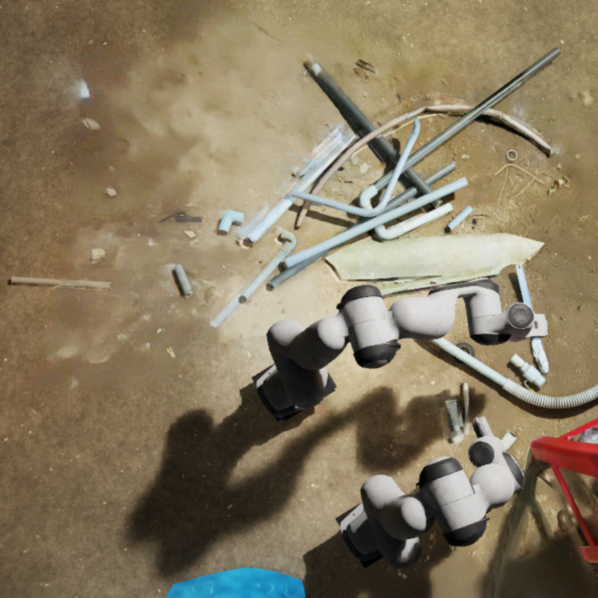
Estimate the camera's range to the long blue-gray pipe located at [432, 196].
344 centimeters.
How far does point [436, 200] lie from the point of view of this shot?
347 centimeters.
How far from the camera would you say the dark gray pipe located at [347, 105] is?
351 centimeters.
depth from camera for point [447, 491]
258 centimeters.
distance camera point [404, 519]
262 centimeters.
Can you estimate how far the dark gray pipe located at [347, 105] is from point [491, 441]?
123 centimeters.
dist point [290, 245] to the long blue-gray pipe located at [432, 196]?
48 centimeters.
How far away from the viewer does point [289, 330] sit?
296 centimeters.
